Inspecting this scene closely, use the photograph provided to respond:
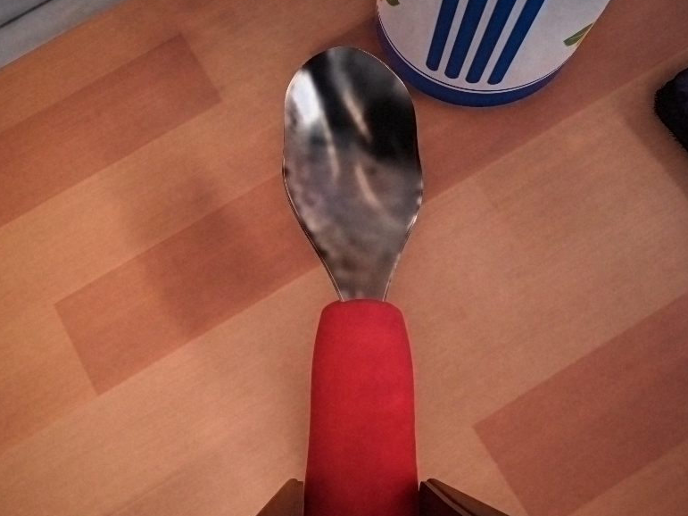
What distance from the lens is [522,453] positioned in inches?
6.04

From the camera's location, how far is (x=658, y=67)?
0.583 ft

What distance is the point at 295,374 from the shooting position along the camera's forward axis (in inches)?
6.19

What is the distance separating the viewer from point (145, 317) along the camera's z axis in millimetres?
160

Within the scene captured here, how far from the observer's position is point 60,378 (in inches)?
6.15

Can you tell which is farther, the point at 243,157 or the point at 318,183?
the point at 243,157

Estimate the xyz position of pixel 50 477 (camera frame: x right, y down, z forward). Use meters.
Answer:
(-0.080, 0.059, 0.151)

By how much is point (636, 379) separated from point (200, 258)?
12.3 centimetres

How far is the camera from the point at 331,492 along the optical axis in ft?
0.326

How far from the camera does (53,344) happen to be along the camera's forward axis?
0.520ft

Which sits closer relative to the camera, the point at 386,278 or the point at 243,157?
the point at 386,278

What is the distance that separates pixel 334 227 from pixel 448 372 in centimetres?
6.2

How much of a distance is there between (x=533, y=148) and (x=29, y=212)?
0.495 feet

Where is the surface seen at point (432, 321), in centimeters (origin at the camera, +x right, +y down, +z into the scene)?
(2.4, 1.8, 16.1)

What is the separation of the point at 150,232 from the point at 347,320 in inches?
3.30

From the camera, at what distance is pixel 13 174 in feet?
0.555

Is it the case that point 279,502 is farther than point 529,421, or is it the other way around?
point 529,421
